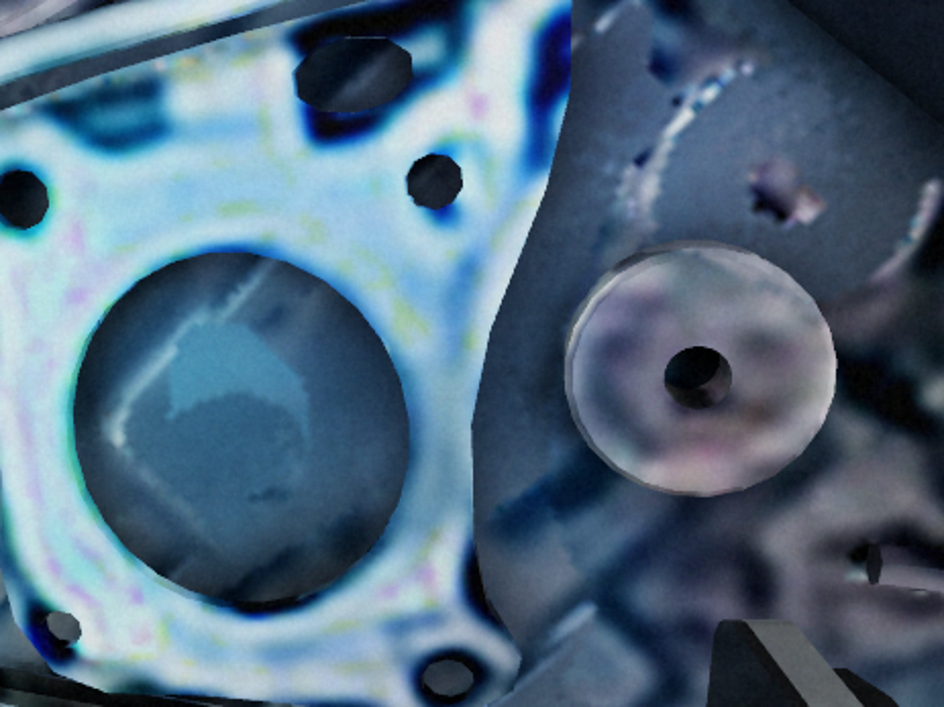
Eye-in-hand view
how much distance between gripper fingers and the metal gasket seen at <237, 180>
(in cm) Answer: ~6.0cm.
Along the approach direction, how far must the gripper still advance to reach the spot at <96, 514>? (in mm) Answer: ~26mm.
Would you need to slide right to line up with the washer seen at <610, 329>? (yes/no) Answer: Yes.
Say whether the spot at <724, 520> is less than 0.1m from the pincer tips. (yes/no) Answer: Yes.
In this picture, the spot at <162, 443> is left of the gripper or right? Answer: Left.
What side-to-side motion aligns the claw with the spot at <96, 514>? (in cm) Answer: Left: 3.5cm.
